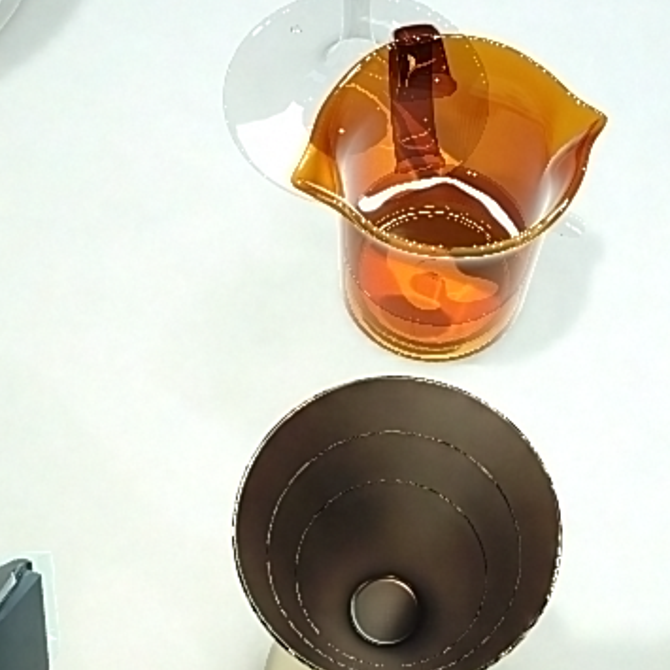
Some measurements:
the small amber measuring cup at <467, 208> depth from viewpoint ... 0.299 m
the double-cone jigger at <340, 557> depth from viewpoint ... 0.187 m
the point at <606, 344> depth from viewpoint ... 0.302 m
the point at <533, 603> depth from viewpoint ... 0.149 m
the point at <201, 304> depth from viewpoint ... 0.309 m
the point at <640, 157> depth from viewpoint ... 0.329 m
